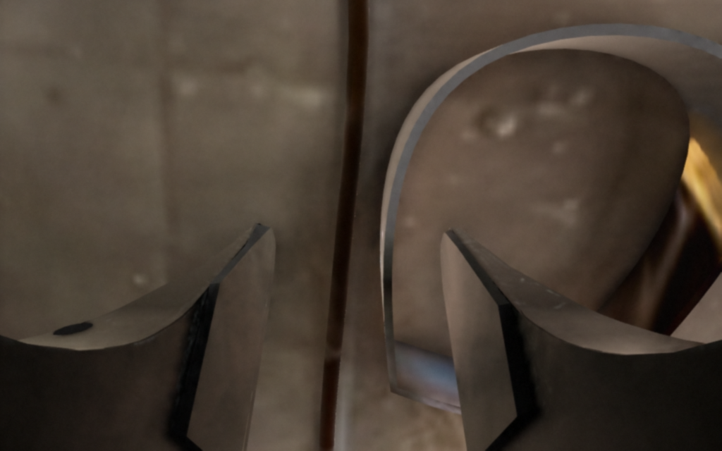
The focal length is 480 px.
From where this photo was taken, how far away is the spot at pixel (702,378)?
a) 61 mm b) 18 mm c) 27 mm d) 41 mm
d
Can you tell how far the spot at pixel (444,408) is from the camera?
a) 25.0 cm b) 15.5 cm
b
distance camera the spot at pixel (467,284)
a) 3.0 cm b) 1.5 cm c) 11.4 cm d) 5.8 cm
c
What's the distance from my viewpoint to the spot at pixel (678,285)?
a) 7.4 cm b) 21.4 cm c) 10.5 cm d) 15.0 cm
d
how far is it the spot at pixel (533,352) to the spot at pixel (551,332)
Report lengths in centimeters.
0.8 cm
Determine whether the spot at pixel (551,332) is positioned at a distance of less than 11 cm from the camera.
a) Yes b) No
a
